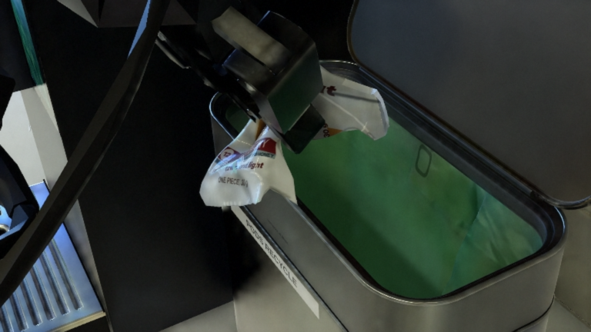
| farther from camera (the point at (545, 74) vs the point at (180, 329)) | The point at (180, 329). |
| depth to the crumpled wrapper at (248, 167) | 13.4 inches. |
| farther from camera (the point at (348, 318) vs the point at (143, 148)) | The point at (143, 148). |
